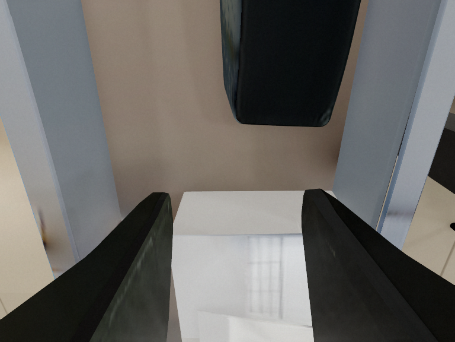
Gripper-to-spot at (280, 25) alignment offset, please. Tell me briefly. -> The move is 0.013 metres right and 0.055 metres up.
Relative to the gripper, how far over to the left or right is the spot at (28, 96)? Tell me briefly. -> From here, 0.058 metres left.
Which way should you move, and how far in each direction, so you point directly at the spot at (136, 98)? Tell me briefly. -> Correction is 0.041 metres left and 0.031 metres up.
In this camera frame, is the spot at (28, 96) above or below where the gripper is pointing, i.e. should it move up or down? Tell me briefly. -> Nudge it up.
If we only count the gripper's forward direction, how far is the spot at (28, 96) from the fingertips? Tell me briefly. -> 0.011 metres forward.
Please report the distance between the lens and the spot at (280, 25). Tell me briefly. -> I'd say 0.084 metres.
